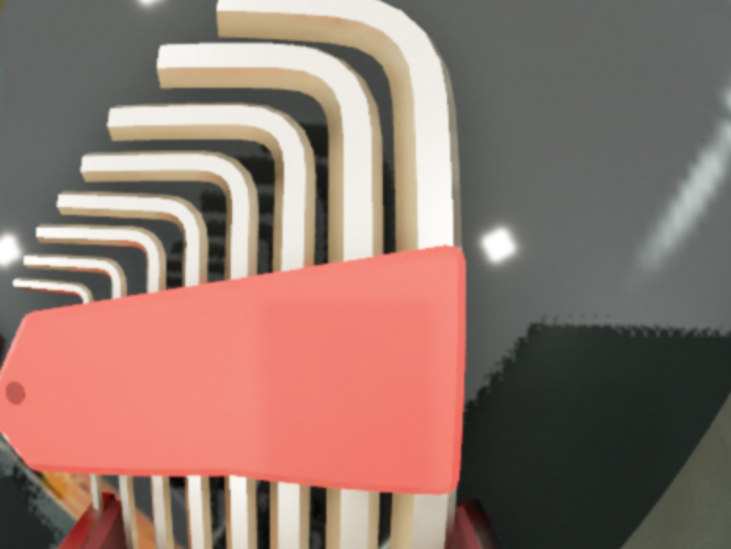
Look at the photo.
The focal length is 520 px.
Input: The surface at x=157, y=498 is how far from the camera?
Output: 3.4 inches.
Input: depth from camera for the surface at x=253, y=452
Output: 3.2 inches.
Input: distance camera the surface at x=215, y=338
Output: 3.2 inches.
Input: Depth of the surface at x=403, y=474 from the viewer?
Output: 3.3 inches.
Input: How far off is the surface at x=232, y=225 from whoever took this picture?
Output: 3.5 inches.
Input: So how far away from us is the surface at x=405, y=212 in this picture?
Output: 3.6 inches.
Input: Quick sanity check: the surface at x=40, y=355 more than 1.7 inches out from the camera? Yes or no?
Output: Yes.
